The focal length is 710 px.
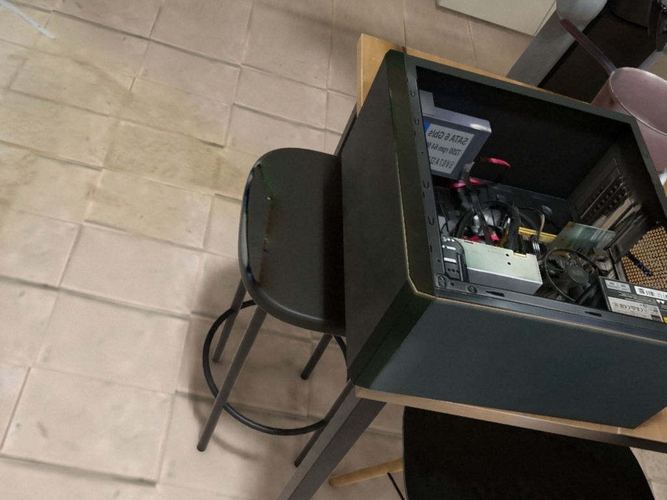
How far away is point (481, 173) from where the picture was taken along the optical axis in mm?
1140

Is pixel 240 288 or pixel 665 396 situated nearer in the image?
pixel 665 396

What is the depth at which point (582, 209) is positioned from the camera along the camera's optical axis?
3.717 feet

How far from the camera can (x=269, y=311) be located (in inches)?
41.02

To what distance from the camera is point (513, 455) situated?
122.9 cm

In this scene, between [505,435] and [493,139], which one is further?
[505,435]

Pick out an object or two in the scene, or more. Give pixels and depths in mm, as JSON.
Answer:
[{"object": "black computer case", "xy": [549, 159], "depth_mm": 1118}, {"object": "black stool", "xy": [291, 181], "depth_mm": 1189}]

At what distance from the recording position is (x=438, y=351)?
30.50 inches

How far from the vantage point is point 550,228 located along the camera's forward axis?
3.672 feet

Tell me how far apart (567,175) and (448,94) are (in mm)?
265

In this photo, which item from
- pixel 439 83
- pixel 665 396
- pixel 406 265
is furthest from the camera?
pixel 439 83

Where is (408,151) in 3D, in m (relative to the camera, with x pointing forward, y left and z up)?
(0.834, -0.088, 0.115)

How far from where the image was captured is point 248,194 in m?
1.14

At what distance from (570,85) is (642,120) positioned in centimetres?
27.4

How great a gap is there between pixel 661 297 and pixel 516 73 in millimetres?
957

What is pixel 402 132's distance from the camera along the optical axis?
854 mm

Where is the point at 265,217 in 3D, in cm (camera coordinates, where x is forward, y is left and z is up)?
(112.4, 10.7, 5.1)

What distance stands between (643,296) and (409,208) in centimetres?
29.8
